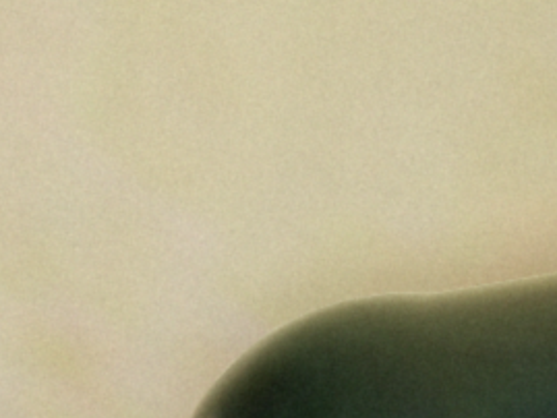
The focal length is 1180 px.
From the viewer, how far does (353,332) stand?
0.065 m

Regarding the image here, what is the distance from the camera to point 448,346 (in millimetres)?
63

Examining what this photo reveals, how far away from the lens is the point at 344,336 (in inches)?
2.55

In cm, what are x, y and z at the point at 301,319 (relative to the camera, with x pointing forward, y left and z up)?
(7.0, -0.1, -0.7)

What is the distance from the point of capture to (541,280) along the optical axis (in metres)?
0.068

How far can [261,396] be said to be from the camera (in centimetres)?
6.4

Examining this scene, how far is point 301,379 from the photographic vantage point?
0.207 feet

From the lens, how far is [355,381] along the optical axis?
2.43 inches

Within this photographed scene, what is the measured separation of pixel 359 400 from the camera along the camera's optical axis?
61mm

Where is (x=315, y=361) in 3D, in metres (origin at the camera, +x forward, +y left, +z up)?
(0.064, -0.002, -0.008)

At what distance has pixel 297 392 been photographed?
6.2cm

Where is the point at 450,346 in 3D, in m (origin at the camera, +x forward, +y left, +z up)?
(0.062, -0.009, -0.007)
